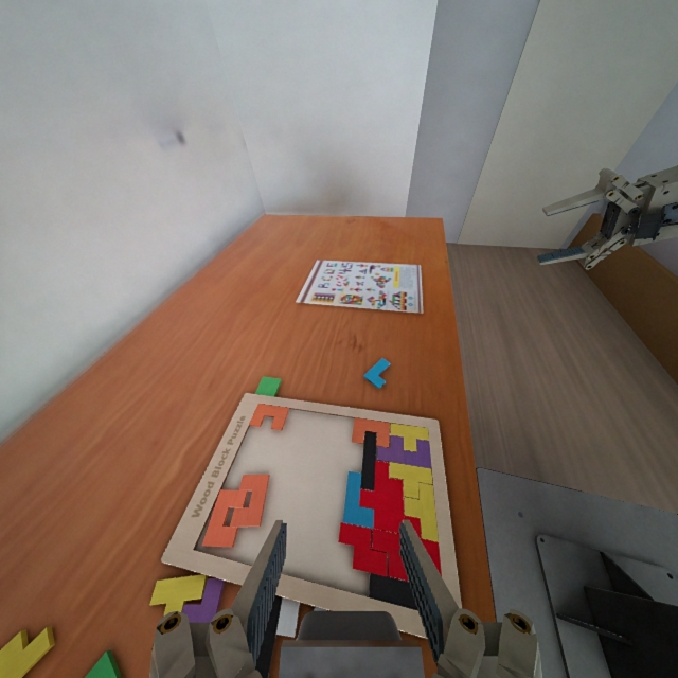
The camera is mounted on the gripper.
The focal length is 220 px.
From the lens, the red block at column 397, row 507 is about 224 mm away.
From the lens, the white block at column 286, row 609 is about 188 mm away.
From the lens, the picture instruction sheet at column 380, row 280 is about 493 mm away.
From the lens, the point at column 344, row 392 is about 323 mm away.
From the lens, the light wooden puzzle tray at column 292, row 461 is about 263 mm away.
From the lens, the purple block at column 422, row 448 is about 260 mm away.
